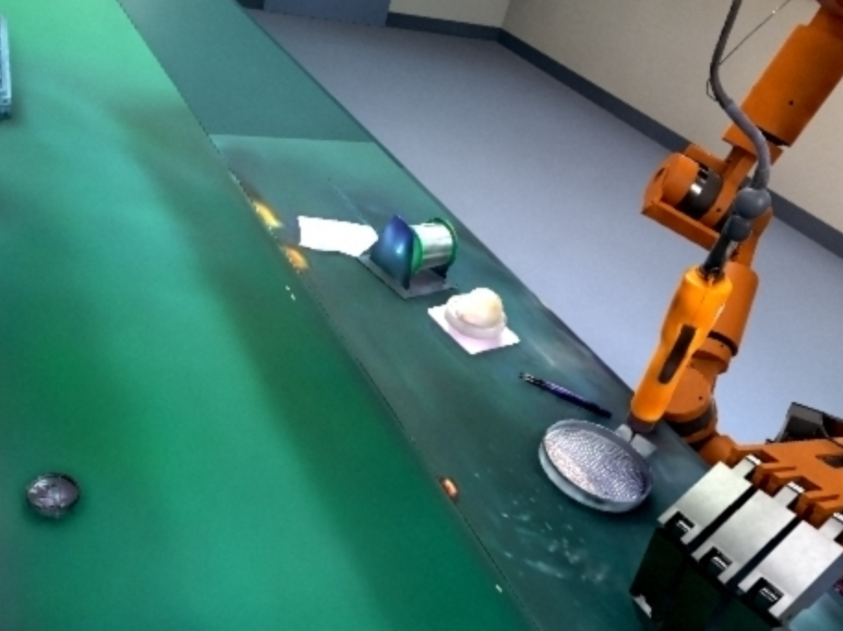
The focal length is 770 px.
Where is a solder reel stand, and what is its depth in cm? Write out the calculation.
Pixel: (434, 244)
Edges: (386, 227), (453, 287)
Size in the image = sqrt((453 - 386)^2 + (287 - 227)^2) = 90 px
Physical size ≈ 12.4 cm
Depth = focal length * physical size / size in the image = 770 * 12.4 / 90 = 106.1 cm
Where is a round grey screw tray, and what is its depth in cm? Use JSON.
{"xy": [618, 469], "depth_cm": 78.6}
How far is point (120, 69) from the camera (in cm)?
139.8
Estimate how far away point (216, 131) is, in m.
1.27
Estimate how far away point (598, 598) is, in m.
0.65
